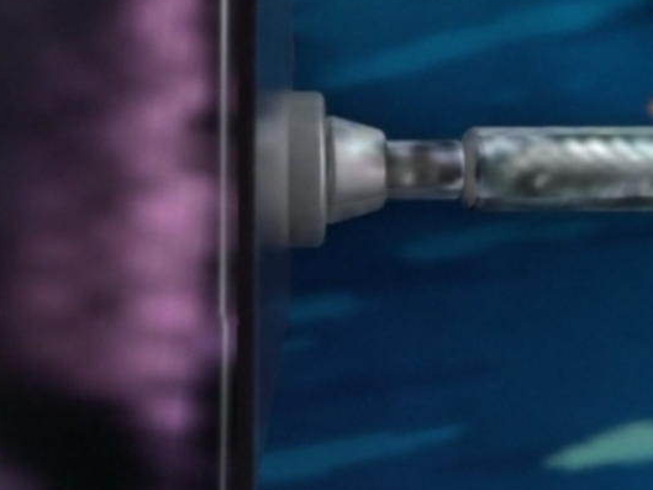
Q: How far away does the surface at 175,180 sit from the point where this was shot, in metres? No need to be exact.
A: Around 0.02m.
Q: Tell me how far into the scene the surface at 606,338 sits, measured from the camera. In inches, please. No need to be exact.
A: About 4in.
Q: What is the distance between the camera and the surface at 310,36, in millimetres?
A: Roughly 105mm from the viewpoint.
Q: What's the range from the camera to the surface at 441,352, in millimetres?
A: Depth: 107mm.
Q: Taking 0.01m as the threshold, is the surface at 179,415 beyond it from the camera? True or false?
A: True.
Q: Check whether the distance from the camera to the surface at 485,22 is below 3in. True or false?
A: False.
